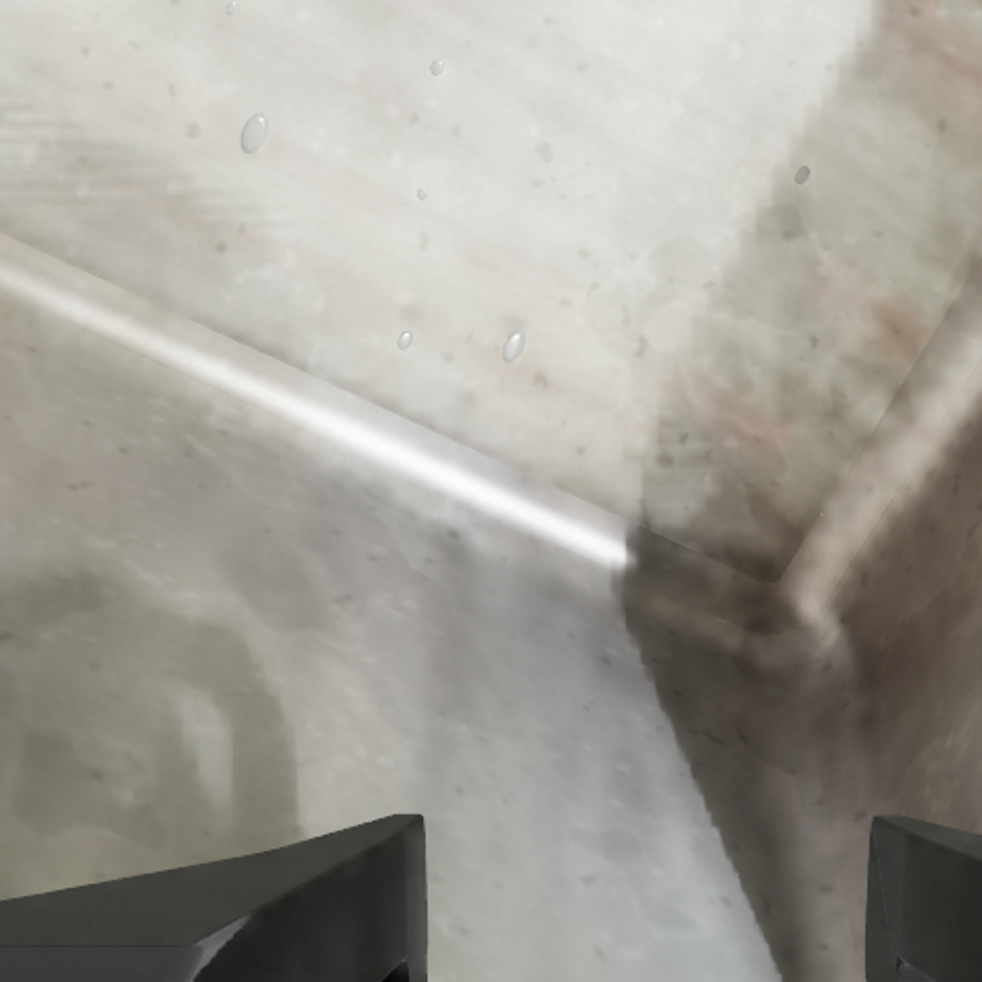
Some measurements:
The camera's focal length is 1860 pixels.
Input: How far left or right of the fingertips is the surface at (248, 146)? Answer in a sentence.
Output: To be in line with the surface at (248, 146), the fingertips should slide 70 millimeters left.
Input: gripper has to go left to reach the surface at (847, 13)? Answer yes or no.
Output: No.
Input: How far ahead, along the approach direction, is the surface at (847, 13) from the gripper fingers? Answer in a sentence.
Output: The approach-axis offset between the TCP and the surface at (847, 13) is 218 millimeters.
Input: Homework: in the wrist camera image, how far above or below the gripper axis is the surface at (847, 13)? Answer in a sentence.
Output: In the end effector frame, the vertical misalignment between the approach axis and the surface at (847, 13) is 65 millimeters up.
